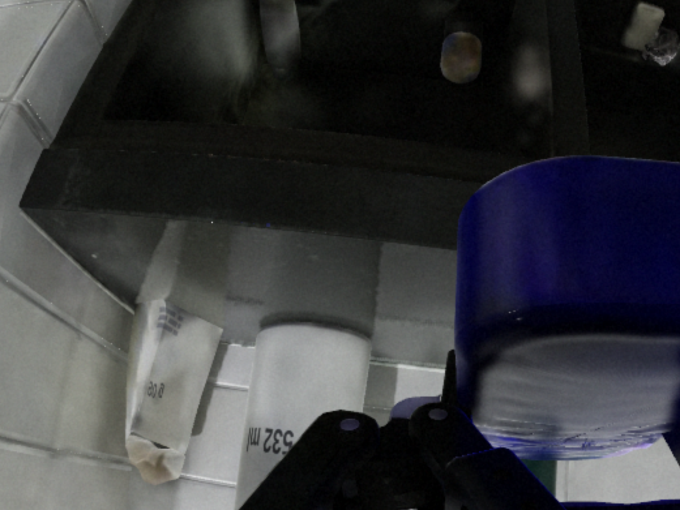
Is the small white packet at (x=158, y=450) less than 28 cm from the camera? No.
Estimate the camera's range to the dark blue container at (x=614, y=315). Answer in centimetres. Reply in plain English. The distance between the lens and the dark blue container at (x=614, y=315) is 6.2 cm.
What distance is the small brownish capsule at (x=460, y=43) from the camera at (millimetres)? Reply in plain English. The z-distance from the camera to the small brownish capsule at (x=460, y=43) is 416 mm.
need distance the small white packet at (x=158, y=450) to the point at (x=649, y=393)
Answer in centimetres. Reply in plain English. The real-world distance between the small white packet at (x=158, y=450) and the point at (x=649, y=393) is approximately 34.7 cm.
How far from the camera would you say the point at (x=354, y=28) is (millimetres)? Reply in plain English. Looking through the camera, the point at (x=354, y=28) is about 480 mm away.
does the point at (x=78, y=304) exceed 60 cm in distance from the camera No.
